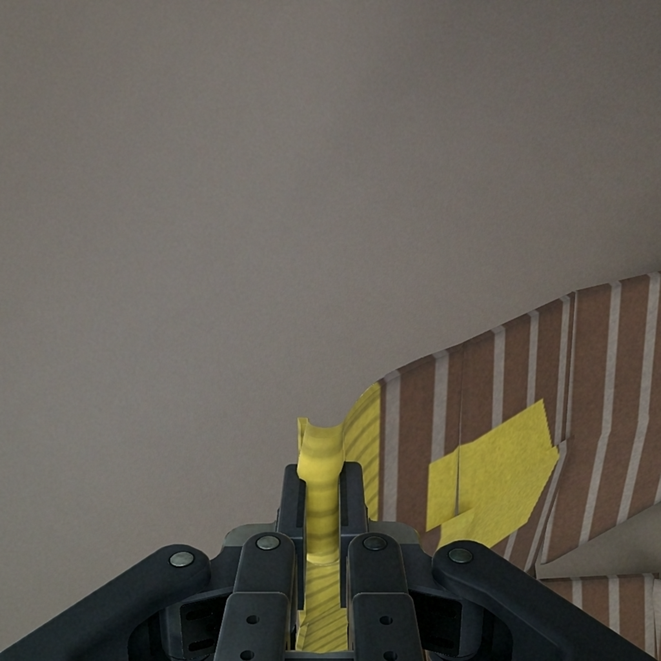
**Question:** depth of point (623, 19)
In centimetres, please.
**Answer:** 34.8 cm

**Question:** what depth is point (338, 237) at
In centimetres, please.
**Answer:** 41.6 cm

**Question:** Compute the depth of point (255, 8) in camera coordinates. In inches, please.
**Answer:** 15.4 in

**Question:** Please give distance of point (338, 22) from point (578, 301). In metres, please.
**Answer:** 0.189 m

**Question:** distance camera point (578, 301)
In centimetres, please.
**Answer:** 32.6 cm

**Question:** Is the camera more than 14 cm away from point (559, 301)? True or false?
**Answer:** True

